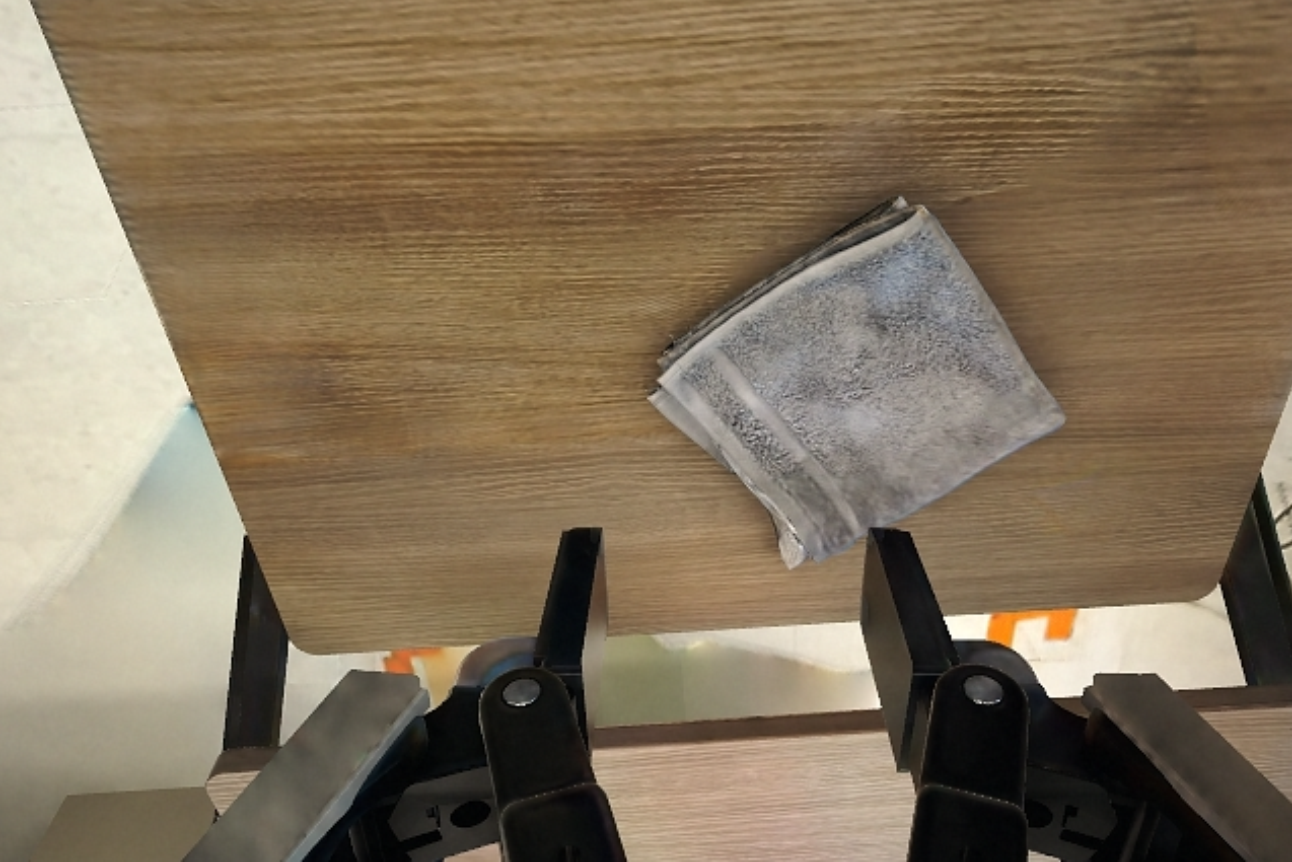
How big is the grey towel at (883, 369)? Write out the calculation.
Real size ~ 17.0 cm
Opposite edges: (726, 467), (992, 302)
Size in the image = sqrt((992 - 726)**2 + (467 - 302)**2) = 313 px
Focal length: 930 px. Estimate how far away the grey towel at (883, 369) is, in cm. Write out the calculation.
Distance = focal length * real size / size in the image = 930 * 17.0 / 313 = 50.5 cm
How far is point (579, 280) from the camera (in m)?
0.486
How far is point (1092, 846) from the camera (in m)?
0.122
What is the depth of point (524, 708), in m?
0.123
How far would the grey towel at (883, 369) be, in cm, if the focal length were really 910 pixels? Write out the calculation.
Distance = focal length * real size / size in the image = 910 * 17.0 / 313 = 49.4 cm
